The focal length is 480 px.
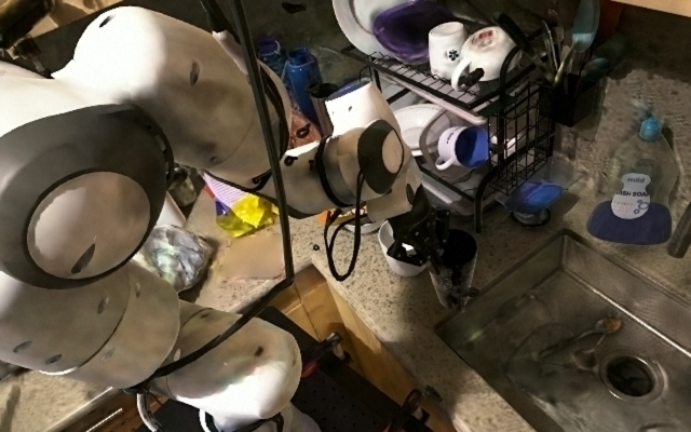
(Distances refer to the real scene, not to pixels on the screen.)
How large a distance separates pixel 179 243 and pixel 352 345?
64.1cm

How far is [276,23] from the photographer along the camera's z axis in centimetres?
145.0

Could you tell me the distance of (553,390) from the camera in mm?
967

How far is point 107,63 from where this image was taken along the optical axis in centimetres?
31.7

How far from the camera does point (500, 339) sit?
1.07m

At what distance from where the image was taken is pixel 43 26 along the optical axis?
2.934ft

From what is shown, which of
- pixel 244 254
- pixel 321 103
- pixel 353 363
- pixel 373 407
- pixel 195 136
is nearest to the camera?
pixel 195 136

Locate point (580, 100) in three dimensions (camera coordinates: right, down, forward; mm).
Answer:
(438, -215, 897)

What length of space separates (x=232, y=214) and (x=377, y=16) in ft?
1.99

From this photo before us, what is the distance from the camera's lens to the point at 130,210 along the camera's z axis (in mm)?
280

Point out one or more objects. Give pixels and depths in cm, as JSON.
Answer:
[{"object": "dish soap bottle", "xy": [637, 185], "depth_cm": 88.4}, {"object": "white mug", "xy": [471, 154], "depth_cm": 115.4}, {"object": "teal utensil", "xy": [585, 22], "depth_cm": 75.0}]

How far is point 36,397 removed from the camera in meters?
1.04

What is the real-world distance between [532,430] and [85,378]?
2.221 feet

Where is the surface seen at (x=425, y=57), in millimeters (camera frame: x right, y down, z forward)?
(175, -343, 1043)

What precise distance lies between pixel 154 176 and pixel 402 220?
1.611 feet

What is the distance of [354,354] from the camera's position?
5.041ft

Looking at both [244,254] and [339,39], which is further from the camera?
[339,39]

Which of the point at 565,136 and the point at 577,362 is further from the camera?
the point at 565,136
